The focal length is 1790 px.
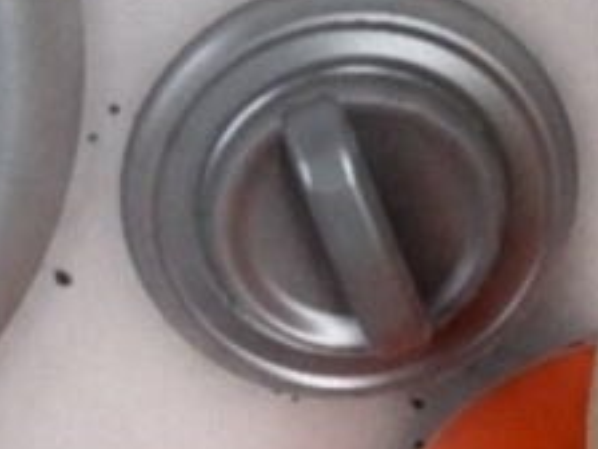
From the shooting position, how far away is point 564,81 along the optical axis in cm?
21.5

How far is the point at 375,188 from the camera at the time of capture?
211mm

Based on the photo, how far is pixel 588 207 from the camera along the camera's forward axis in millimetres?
222

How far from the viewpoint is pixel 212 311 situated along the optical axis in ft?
0.723

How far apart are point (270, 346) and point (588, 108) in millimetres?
49

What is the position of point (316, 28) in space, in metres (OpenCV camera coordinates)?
(0.002, -0.022, 0.205)

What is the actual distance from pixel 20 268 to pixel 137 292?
0.054 feet

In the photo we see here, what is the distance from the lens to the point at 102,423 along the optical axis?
0.232 metres

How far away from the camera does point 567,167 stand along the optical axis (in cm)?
21.6

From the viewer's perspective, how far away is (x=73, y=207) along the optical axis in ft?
0.716

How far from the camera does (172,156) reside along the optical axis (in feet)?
0.694

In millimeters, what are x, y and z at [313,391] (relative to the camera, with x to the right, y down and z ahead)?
(2, 21, 226)
